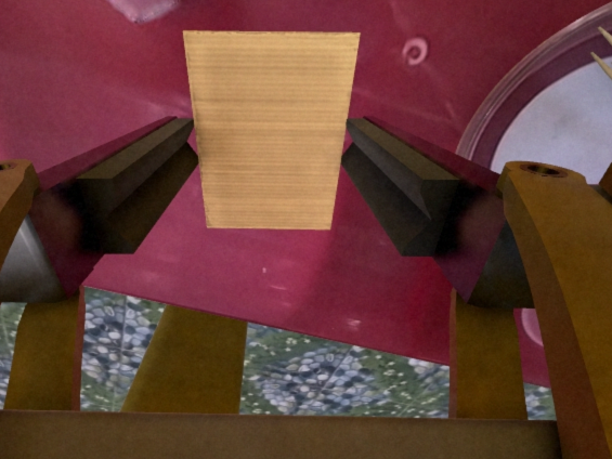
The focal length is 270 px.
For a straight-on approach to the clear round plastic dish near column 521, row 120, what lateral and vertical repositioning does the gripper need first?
right by 0.130 m / up by 0.004 m
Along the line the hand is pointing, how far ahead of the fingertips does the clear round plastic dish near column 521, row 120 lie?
~0.020 m
